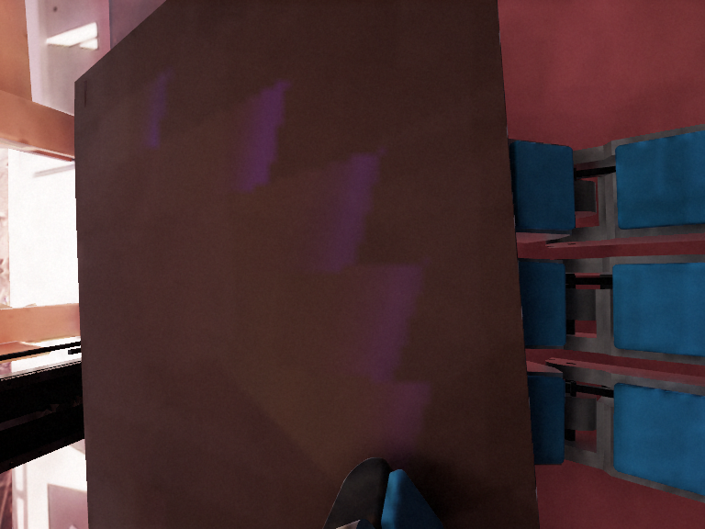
Would you say pixel column 437, row 407 sits under 23 centimetres away from the camera? -> Yes
Compute the depth difference, pixel column 696, row 5 minus pixel column 422, row 100. Use a full sentence. -> Taking pixel column 422, row 100 as the reference, pixel column 696, row 5 is farther away by 4.3 centimetres.
Please report the distance between the lens and pixel column 461, row 73. Use a full sentence. -> Pixel column 461, row 73 lies at roughly 10.1 centimetres from the camera.
